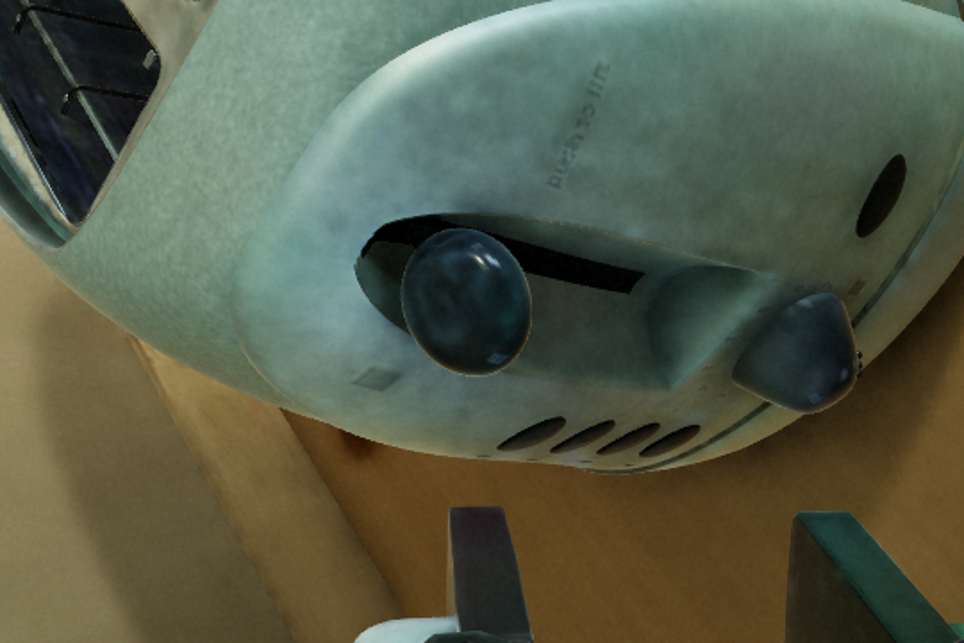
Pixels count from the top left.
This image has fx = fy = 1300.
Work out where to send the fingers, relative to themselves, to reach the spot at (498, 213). 1.7 centimetres to the left, 4.1 centimetres up and 4.3 centimetres forward
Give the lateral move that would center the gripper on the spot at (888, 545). 8.4 centimetres to the right
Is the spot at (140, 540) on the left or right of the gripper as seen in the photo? left
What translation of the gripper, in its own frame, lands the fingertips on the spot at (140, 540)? 11.1 centimetres to the left, 8.6 centimetres down and 20.5 centimetres forward
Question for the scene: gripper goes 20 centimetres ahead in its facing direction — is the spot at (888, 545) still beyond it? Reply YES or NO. NO
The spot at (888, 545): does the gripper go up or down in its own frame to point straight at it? down
